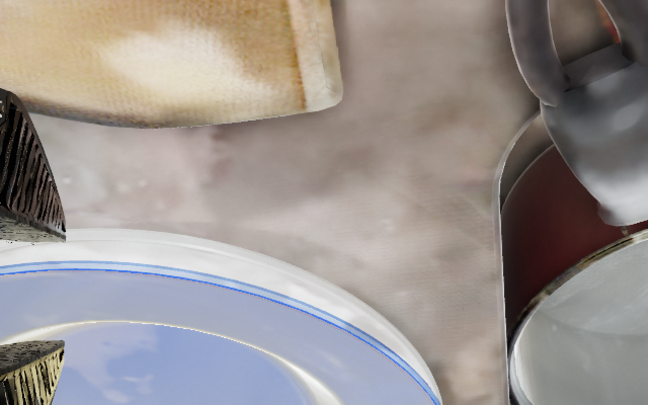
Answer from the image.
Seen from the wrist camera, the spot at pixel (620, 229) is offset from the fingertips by 18.7 cm to the right.
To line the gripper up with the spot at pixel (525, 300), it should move 15.3 cm to the right and 0.6 cm down.
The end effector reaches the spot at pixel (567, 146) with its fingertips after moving 14.1 cm to the right, 4.0 cm up and 1.9 cm forward.
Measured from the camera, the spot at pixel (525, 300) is 34.5 cm away.
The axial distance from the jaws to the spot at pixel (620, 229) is 13.0 cm.
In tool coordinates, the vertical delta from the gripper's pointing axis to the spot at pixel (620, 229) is 2.4 cm up.
